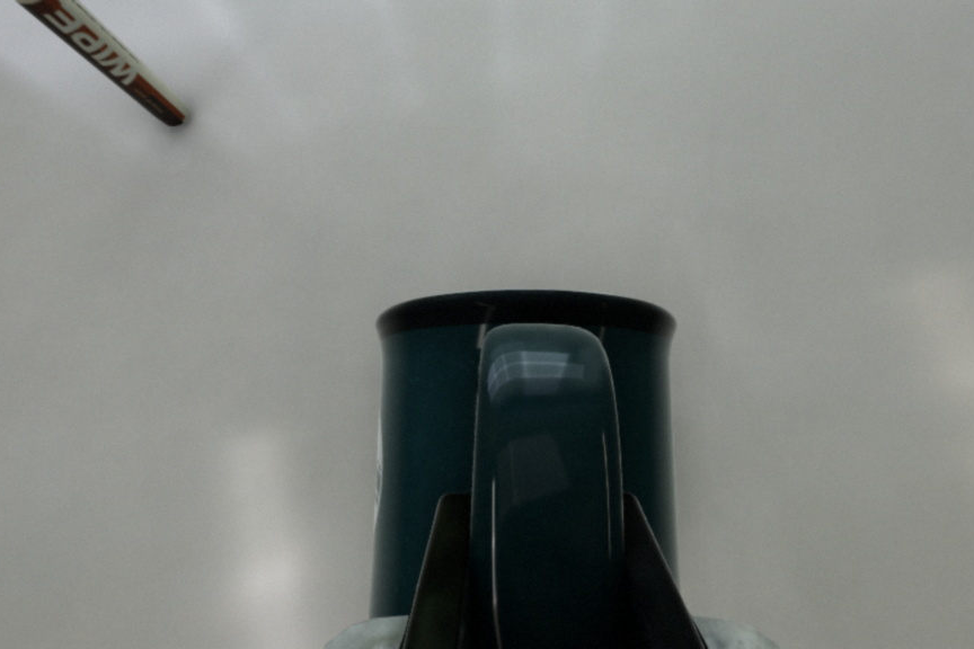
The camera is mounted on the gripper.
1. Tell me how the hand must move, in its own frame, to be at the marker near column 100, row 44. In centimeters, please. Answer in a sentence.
From the current fingertip position, the marker near column 100, row 44 is reached by moving 18.8 centimetres left, 14.1 centimetres up and 13.4 centimetres forward.
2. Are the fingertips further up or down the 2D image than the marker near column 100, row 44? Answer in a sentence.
The fingertips are further down in the 2D image.
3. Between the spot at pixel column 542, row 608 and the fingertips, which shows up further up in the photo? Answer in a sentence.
In the photo, the fingertips appear further up.
